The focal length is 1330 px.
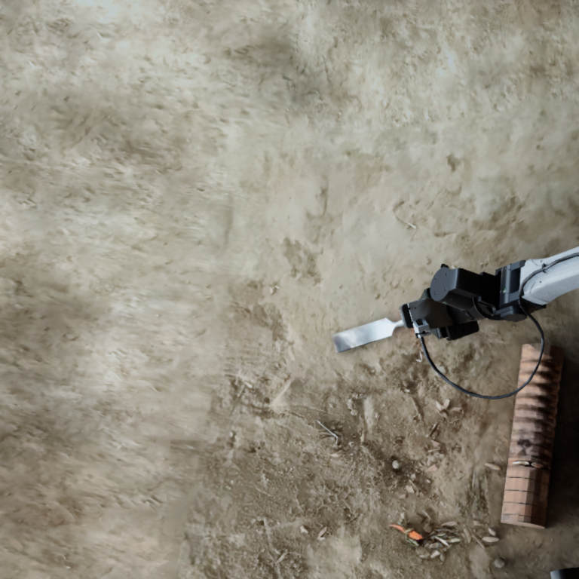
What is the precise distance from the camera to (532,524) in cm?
217.9

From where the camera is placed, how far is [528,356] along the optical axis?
90.06 inches

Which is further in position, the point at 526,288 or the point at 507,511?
the point at 507,511

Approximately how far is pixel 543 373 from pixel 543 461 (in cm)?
15.4

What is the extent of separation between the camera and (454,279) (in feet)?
6.887

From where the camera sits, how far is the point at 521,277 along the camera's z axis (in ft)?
6.792

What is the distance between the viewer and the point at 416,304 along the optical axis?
2.200 meters

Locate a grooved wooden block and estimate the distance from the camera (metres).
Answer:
(527, 503), 2.187 metres

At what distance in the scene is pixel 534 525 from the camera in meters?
2.187

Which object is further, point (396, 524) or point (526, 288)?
point (396, 524)

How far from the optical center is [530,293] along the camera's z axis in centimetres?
204.9

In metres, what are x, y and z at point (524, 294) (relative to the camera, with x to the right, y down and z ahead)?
(0.364, 0.008, 2.056)

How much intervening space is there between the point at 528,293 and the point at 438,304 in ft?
0.662

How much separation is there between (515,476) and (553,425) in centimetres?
11.2

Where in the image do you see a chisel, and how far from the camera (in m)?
(351, 341), 2.346 m

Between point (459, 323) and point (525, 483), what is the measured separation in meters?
0.288

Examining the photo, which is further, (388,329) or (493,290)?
(388,329)

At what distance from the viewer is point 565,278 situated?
6.531 ft

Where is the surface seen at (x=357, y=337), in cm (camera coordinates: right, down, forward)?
(12.1, 8.5, 234.5)
